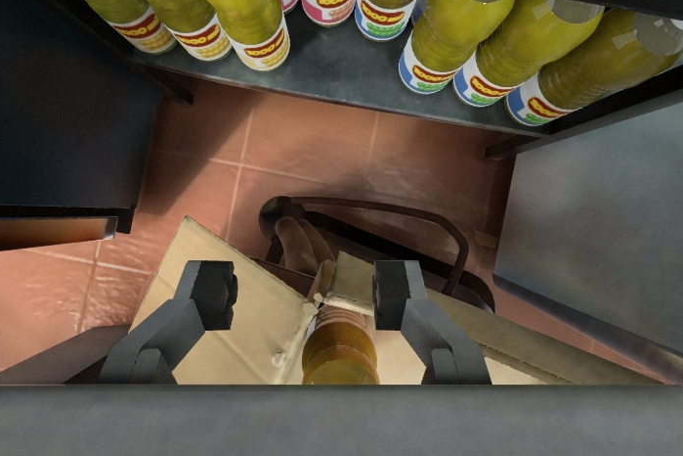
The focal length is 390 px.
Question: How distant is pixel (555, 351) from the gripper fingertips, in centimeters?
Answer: About 27.5 cm.

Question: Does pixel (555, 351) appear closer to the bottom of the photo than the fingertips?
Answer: Yes.

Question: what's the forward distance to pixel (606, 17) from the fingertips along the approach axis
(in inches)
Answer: About 12.3 in.

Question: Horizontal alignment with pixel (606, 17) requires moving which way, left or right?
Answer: Right.

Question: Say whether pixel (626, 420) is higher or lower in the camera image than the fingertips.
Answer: Lower.

